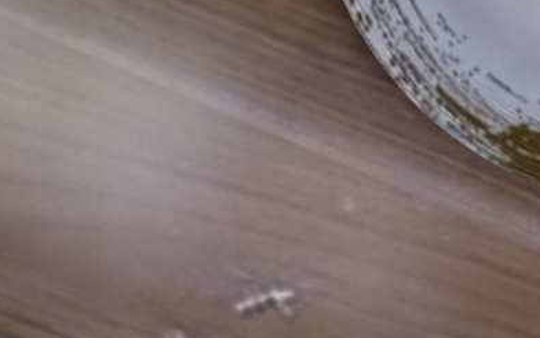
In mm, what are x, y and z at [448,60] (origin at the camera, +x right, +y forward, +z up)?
(63, 438, 38)

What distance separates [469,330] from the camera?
0.47m

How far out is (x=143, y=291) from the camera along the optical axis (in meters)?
0.45

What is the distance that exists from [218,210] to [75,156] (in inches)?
2.10

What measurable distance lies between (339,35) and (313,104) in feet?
0.09

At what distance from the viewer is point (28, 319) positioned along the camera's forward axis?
1.471ft

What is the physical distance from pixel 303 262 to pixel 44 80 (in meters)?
0.11

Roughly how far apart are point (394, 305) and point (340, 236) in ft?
0.11

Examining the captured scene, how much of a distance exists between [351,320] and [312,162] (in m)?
0.06

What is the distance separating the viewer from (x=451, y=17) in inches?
17.29

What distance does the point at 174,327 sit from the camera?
0.45m

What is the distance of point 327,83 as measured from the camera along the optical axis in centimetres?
44.9

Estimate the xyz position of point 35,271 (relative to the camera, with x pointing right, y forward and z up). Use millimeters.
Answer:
(-82, 447, -35)

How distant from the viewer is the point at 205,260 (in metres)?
0.45

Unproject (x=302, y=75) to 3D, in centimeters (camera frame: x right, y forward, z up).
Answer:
(1.2, 44.7, 3.3)

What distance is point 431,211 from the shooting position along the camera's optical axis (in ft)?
1.50

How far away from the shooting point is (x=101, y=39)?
1.441ft

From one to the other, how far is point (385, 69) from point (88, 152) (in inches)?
4.28
